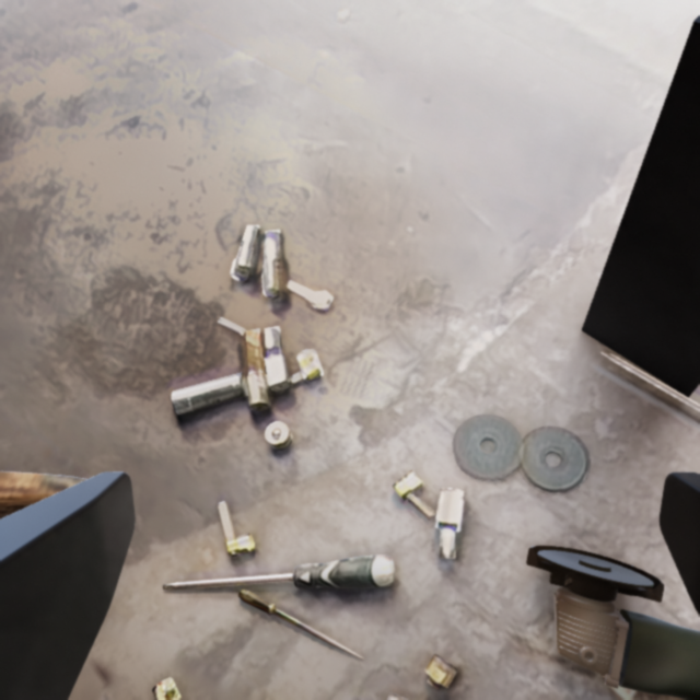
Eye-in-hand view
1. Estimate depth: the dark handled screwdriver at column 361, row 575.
694 millimetres
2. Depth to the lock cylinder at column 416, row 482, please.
743 millimetres
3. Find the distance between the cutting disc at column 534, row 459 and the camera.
756 millimetres
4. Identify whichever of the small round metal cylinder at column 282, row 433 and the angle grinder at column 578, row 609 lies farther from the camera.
The small round metal cylinder
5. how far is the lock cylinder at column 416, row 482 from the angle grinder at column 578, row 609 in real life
206 millimetres
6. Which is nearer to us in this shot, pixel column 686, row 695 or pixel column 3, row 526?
Pixel column 3, row 526
